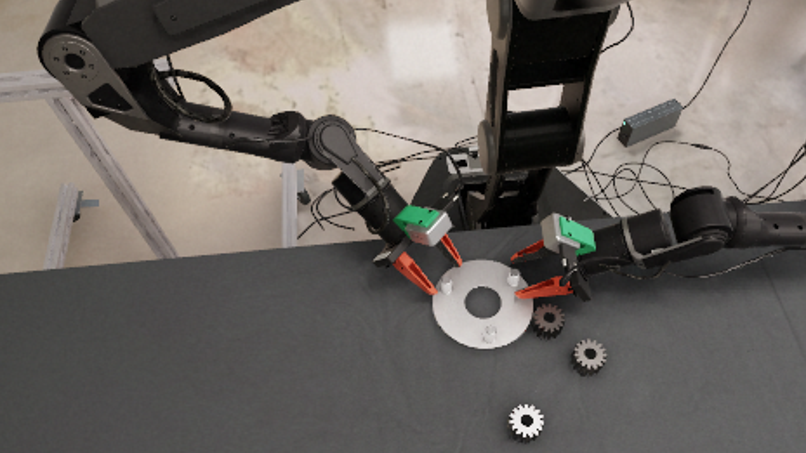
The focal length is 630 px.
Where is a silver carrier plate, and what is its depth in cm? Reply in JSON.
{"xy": [462, 325], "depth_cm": 84.6}
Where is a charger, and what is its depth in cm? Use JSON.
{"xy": [654, 124], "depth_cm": 217.0}
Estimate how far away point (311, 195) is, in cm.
212.7
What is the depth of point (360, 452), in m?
0.771
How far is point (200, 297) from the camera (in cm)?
88.1
